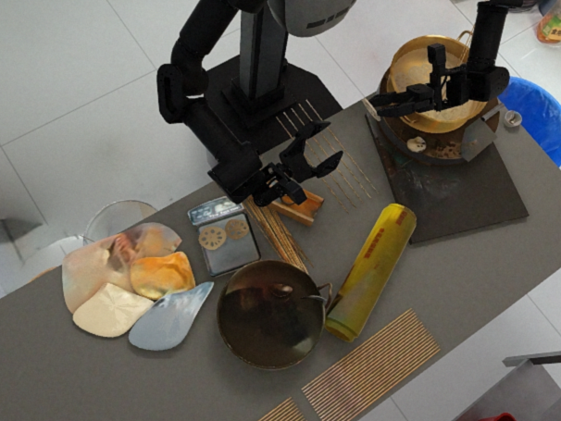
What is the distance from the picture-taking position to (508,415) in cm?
175.8

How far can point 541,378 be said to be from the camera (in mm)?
1979

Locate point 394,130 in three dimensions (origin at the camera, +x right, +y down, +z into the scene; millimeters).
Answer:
(355, -247, 1579)

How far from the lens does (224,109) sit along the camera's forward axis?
214.2 centimetres

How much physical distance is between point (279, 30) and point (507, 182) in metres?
0.902

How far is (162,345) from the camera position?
4.419ft

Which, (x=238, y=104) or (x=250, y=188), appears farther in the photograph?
(x=238, y=104)

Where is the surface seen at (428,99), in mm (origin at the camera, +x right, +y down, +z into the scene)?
(383, -288, 1319)

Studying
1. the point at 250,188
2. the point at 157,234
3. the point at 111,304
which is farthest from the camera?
the point at 157,234

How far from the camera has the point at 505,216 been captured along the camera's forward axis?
158.5 cm

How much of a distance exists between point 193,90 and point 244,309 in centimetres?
59.3

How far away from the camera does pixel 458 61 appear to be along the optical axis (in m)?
1.589

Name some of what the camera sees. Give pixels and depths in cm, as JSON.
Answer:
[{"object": "yellow cling film roll", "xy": [343, 325], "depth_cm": 134.4}, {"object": "round brown stand", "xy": [449, 148], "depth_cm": 157.7}, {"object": "dark cutting board", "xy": [442, 193], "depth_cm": 159.1}, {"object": "cream packet", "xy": [103, 313], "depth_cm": 137.3}, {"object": "dark brown pan", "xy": [271, 291], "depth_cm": 139.6}, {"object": "grey digital scale", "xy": [225, 210], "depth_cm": 149.8}]

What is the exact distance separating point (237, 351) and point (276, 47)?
41.79 inches

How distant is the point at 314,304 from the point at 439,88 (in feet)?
2.203

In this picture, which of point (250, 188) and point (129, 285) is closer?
point (250, 188)

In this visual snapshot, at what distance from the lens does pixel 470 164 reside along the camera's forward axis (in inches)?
64.39

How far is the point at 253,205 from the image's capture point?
1533mm
